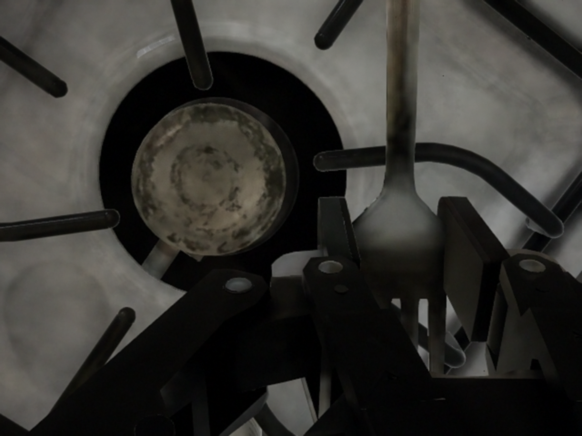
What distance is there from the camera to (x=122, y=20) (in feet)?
0.820

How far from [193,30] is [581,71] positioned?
0.140 meters

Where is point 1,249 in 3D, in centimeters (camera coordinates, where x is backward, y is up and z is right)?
(-26.4, -1.3, -12.0)

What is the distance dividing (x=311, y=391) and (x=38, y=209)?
0.583ft

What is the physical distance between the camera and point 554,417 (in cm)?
9.3

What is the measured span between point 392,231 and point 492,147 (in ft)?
0.383

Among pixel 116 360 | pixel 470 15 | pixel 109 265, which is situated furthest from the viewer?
pixel 109 265

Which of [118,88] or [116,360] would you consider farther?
[118,88]

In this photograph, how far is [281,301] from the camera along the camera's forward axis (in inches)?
4.94

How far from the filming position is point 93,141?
0.255 metres

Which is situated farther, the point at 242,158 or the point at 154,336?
the point at 242,158

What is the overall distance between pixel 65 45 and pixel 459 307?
186 millimetres

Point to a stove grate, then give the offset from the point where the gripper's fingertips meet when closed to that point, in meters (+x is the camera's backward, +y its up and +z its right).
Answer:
(548,221), offset (-0.039, 0.002, 0.059)

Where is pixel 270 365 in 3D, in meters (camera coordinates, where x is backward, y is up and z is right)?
(-0.122, -0.028, -0.004)

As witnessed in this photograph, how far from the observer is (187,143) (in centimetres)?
24.6

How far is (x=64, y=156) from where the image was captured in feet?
0.848

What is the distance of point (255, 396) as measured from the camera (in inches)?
4.95

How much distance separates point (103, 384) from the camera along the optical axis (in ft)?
0.311
